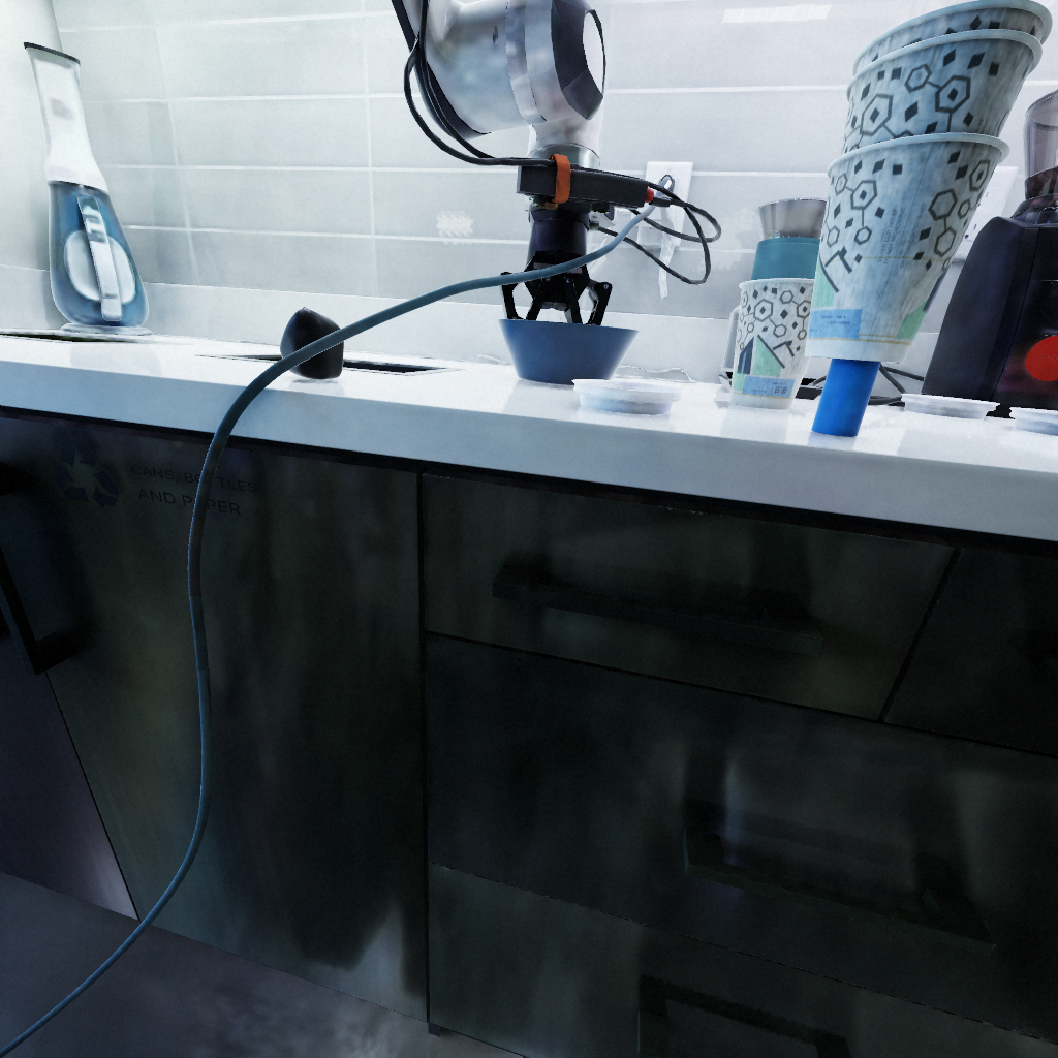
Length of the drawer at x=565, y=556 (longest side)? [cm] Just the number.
35.3
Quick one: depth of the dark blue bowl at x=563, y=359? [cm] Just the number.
53.8
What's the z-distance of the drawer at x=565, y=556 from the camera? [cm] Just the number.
35.4
